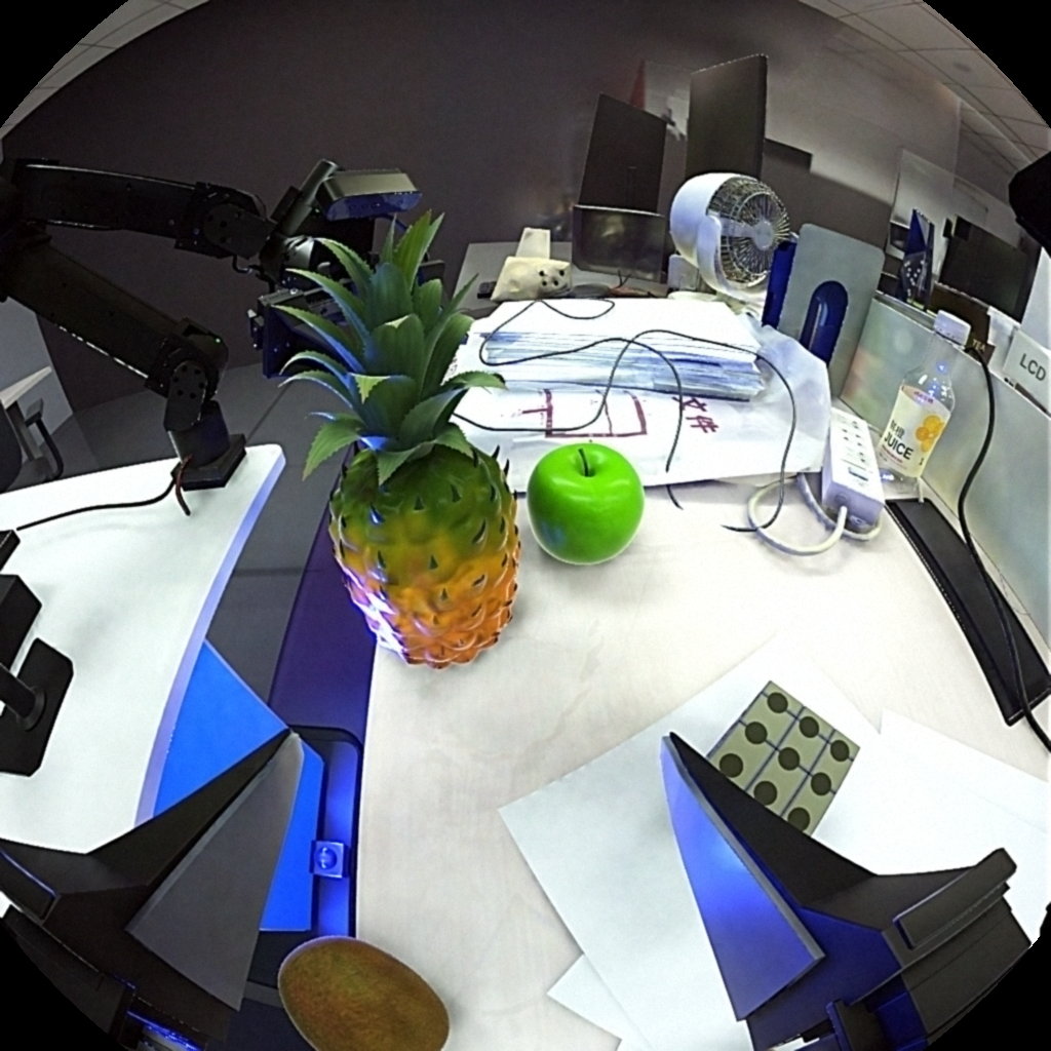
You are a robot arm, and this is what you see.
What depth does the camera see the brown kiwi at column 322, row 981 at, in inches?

3.5 in.

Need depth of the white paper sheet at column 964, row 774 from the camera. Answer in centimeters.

16.3 cm.

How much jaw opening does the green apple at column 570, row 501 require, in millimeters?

74 mm.

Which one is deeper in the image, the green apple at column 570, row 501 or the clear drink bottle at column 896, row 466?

The clear drink bottle.

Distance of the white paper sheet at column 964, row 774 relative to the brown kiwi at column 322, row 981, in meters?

0.365 m.

